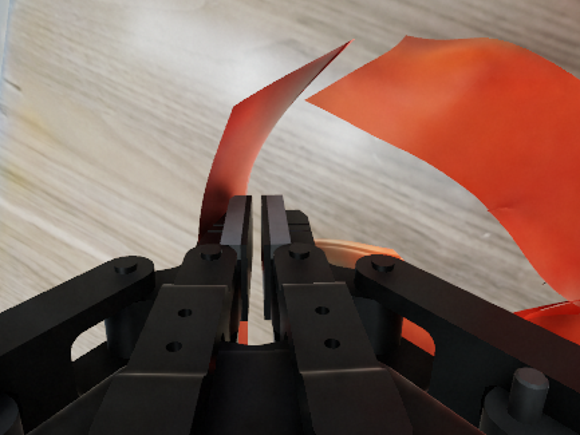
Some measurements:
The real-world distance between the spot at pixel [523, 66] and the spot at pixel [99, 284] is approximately eleven centimetres.
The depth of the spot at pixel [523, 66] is twelve centimetres.
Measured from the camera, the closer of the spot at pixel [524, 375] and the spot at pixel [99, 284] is the spot at pixel [524, 375].
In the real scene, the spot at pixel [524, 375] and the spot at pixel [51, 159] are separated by twenty-nine centimetres, point to point.
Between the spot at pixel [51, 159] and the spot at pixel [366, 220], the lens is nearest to the spot at pixel [366, 220].
